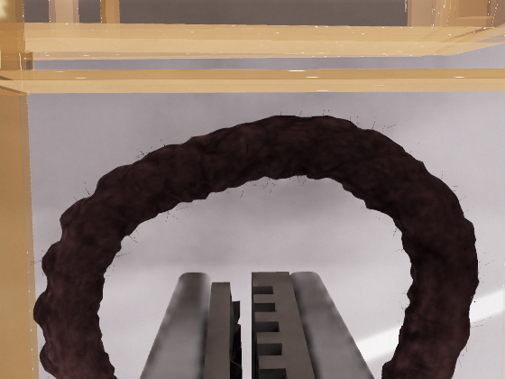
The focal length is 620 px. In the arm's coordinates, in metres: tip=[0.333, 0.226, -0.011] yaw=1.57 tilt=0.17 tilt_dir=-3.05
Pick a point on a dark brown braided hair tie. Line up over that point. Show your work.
Dark brown braided hair tie: pixel (70, 296)
Going straight down, the gripper lands at: (247, 311)
Error right in the image: about -0.024 m
Error up in the image: about 0.004 m
Image right, in the arm's axes = (cos(yaw), sin(yaw)) = (cos(1.57), sin(1.57)) = (0.001, 1.000)
Image up, in the arm's axes = (-sin(yaw), cos(yaw)) = (-1.000, 0.001)
Move = error right * image right + error up * image up = -0.024 * (0.001, 1.000) + 0.004 * (-1.000, 0.001) = (-0.004, -0.024) m
Target = tip + move = (0.333, 0.226) + (-0.004, -0.024) = (0.329, 0.202) m
Length of the move = sqrt((-0.004)^2 + (-0.024)^2) = 0.024 m
Lined up to begin with (within 0.02 m)? 0.024 >= 0.02, so no
